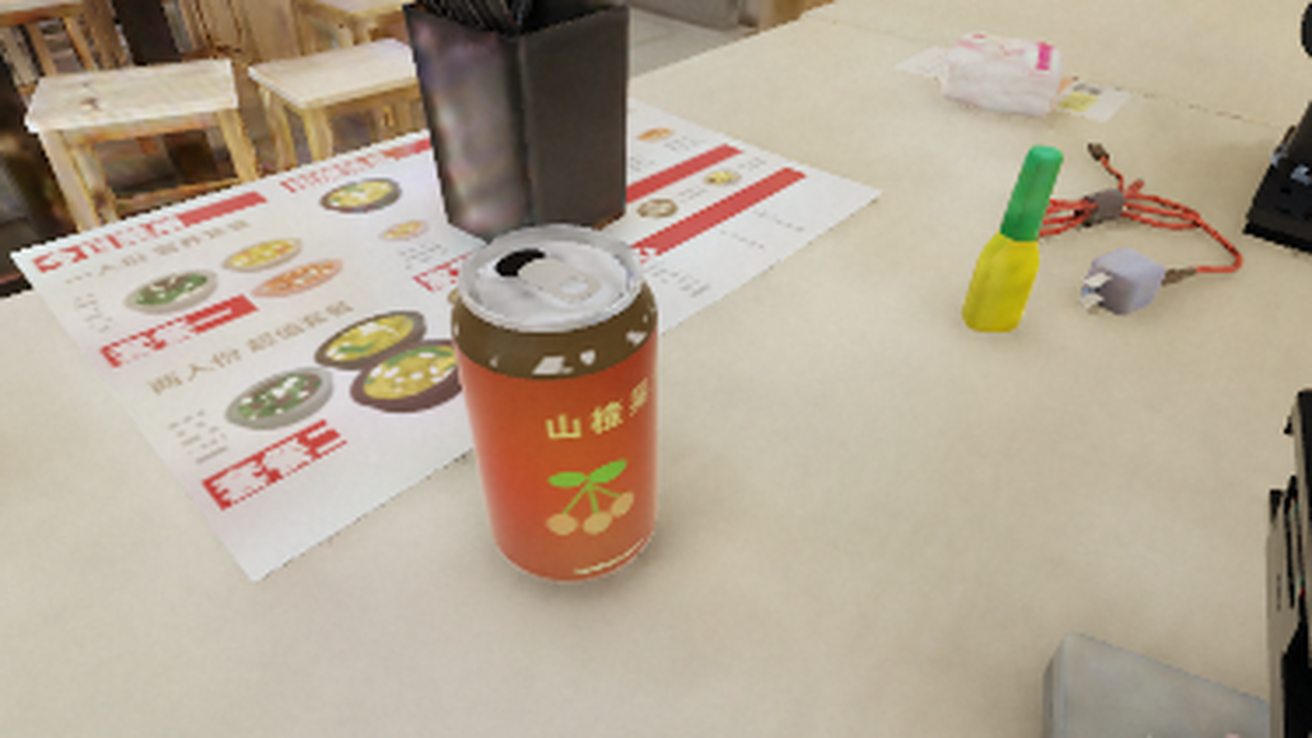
the red drink can located at (572, 442) real width = 5.8 cm
the red drink can located at (572, 442) tip-to-tip length = 12.0 cm
the black chopstick holder located at (561, 82) distance from viewpoint = 39.7 cm
